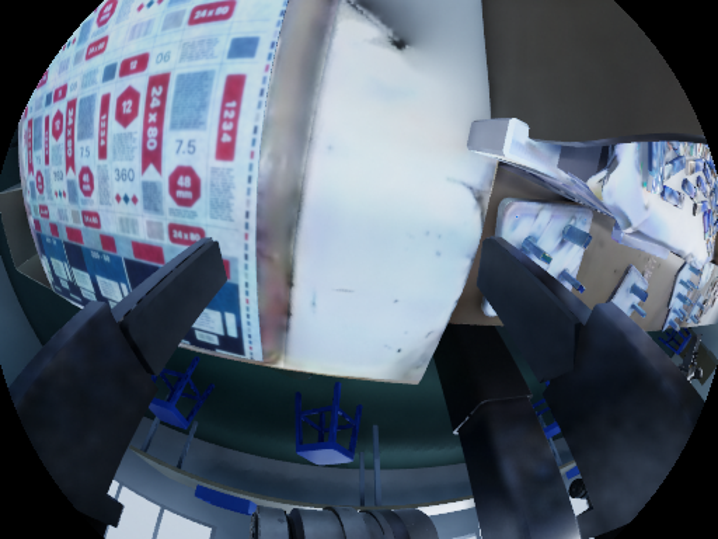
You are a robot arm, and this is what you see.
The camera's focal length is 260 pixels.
With depth held fixed, what translation aligns the gripper with the spot at pixel x=187, y=171? [millimeters] Reply in plain English. Shift 158mm to the left and 24mm up.
Hey, is the white rectangular slab located at x=407, y=129 within 120mm of your fingertips right now? No.
how far in front of the tool tip is the spot at pixel x=522, y=223, along the approach
[millimeters] Reply in plain English. 164mm from the fingertips.
How far off are the gripper fingertips from the spot at pixel x=194, y=212? [millimeters] Reply in plain English. That's about 216mm.
sideways move needed to align with the spot at pixel x=522, y=223? [millimeters] Reply in plain English. Maybe 180mm to the right.
